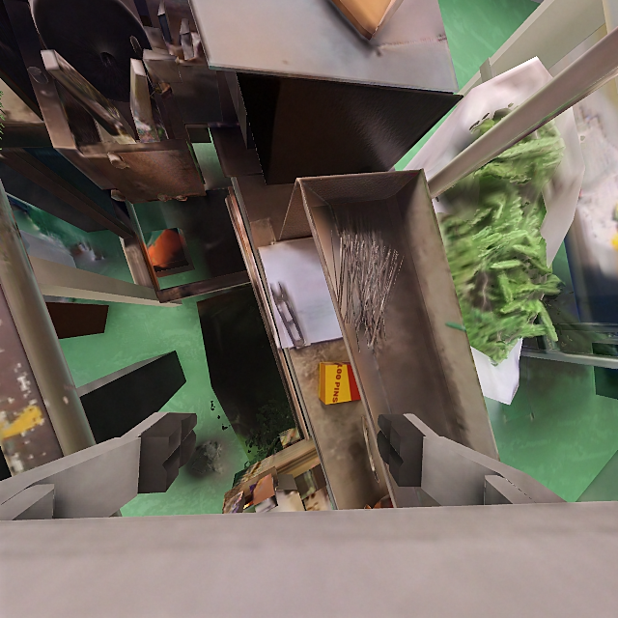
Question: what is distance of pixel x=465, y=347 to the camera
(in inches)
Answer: about 8.6 in

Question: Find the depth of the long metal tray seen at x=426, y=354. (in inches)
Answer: about 10.3 in

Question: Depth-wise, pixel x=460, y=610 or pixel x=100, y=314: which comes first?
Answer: pixel x=460, y=610

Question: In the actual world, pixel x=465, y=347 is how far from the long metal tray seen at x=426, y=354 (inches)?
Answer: about 2.0 in

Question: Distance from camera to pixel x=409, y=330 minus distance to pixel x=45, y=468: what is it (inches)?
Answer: about 8.2 in

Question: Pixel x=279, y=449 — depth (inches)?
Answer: about 19.8 in

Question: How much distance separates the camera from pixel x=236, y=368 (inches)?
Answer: about 29.0 in

